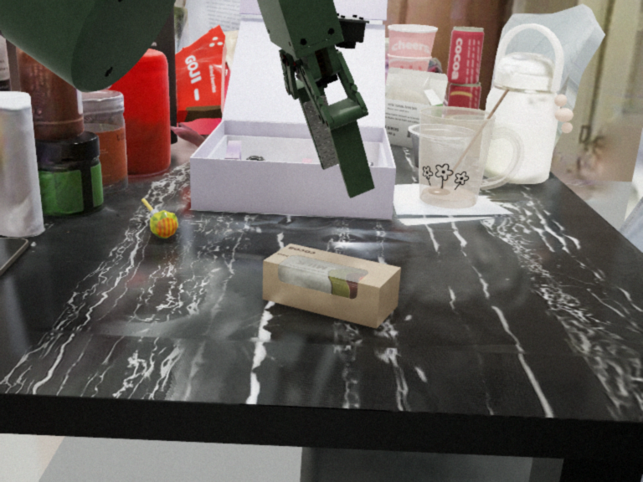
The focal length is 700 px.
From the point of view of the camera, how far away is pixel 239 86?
1.009 meters

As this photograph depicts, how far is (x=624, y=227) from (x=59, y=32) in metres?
1.006

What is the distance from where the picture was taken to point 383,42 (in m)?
1.070

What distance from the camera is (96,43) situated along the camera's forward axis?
258 millimetres

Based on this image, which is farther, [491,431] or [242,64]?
[242,64]

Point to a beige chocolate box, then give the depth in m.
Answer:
(301,271), 0.550 m

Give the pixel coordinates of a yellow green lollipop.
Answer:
(167, 224)

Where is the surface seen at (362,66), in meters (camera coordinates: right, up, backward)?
(0.061, 0.257, -1.038)

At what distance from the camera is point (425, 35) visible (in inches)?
44.82

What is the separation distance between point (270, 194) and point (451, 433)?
15.85 inches

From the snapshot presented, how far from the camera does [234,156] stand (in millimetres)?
801

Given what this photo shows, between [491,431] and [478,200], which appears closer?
[491,431]

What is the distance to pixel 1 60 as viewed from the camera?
2.310 ft

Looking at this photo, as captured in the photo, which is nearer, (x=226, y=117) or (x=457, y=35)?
(x=226, y=117)

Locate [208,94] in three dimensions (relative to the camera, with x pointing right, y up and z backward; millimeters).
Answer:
(-167, 216, -1035)

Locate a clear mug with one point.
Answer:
[455,167]

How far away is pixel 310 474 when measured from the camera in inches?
32.22

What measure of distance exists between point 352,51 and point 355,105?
1.770 feet

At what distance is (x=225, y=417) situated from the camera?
1.439 ft

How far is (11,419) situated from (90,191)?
35.2 cm
